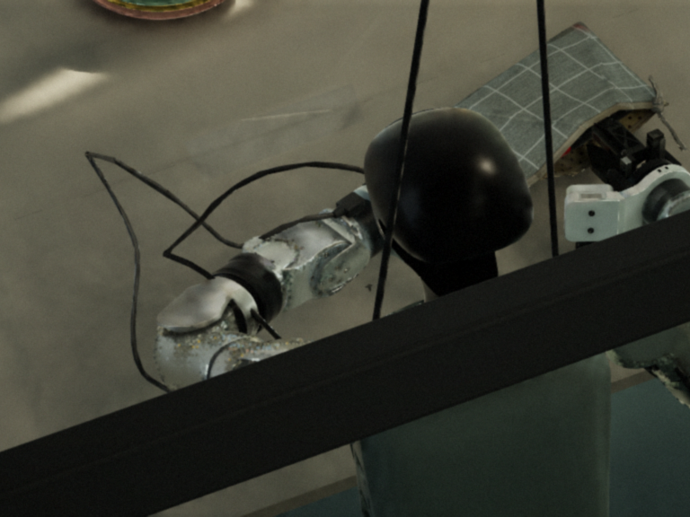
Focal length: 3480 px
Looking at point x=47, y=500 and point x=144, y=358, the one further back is point x=144, y=358.
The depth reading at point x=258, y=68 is 10.8 ft.
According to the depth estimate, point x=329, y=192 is 10.5 ft from the camera.
